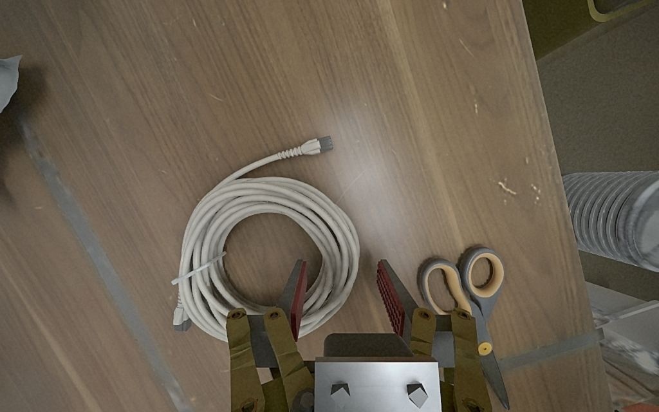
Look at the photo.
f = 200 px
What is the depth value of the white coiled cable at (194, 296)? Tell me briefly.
Close to 17.4 cm.

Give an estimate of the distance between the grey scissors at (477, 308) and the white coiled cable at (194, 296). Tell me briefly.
Roughly 26.6 cm.

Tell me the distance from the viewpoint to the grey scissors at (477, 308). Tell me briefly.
20.2 cm from the camera.

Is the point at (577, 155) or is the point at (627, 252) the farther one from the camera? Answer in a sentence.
The farther one is the point at (577, 155).

